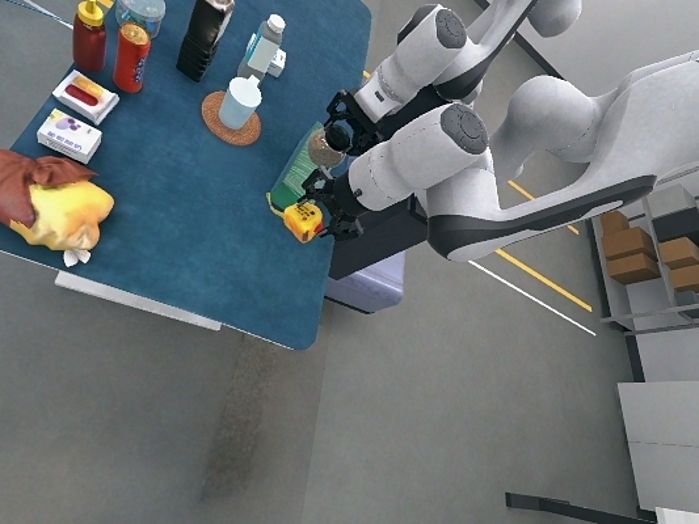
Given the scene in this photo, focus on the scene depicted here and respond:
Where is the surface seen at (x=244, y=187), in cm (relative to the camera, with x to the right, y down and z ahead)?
(-26.2, -18.5, 90.6)

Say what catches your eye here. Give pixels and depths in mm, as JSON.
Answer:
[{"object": "white snack packet", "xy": [80, 92], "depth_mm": 713}, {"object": "yellow tape measure", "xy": [308, 219], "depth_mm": 678}, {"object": "dark red sauce bottle", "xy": [93, 51], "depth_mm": 718}, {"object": "orange red drink can", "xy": [135, 49], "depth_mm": 699}, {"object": "clear drink bottle", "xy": [264, 43], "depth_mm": 883}]

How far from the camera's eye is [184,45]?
2.722 ft

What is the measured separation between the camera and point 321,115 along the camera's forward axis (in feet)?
3.766

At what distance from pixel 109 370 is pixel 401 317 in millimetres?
1423

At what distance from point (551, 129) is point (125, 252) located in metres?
0.833

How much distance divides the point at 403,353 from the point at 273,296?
1316 mm

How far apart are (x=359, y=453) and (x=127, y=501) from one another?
3.084ft

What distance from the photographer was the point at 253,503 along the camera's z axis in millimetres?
1361

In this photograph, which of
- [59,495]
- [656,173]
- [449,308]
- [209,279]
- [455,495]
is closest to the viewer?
[656,173]

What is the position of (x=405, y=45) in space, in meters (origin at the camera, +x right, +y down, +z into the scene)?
(0.095, -0.370, 0.641)

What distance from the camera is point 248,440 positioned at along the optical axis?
1.415 meters

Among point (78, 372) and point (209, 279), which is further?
point (78, 372)

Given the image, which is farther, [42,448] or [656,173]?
[42,448]

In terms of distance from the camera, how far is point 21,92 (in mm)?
1290

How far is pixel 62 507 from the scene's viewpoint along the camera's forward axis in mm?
1041

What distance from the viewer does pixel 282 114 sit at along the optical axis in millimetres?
1053

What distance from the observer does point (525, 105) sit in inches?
26.95
